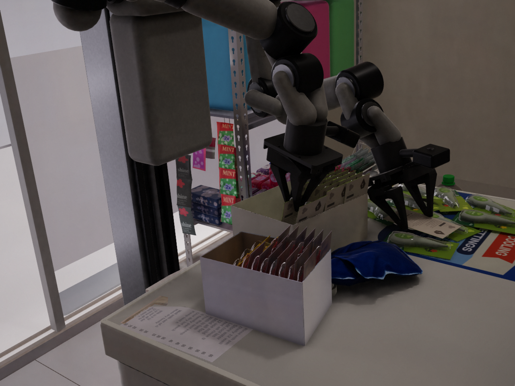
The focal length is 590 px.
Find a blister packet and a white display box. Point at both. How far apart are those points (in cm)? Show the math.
Blister packet: pixel (303, 272), depth ≈ 69.8 cm
White display box: pixel (295, 315), depth ≈ 72.1 cm
Difference across the image ≈ 5.6 cm
Depth difference = 72.1 − 69.8 = 2.3 cm
Distance = √(difference across the image² + depth difference²) = √(5.6² + 2.3²) = 6.1 cm
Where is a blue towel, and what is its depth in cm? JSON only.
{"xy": [358, 267], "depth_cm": 81.9}
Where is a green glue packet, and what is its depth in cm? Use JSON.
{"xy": [478, 218], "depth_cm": 101.4}
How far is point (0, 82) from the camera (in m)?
1.951
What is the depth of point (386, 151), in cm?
98.2
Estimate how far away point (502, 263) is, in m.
0.894
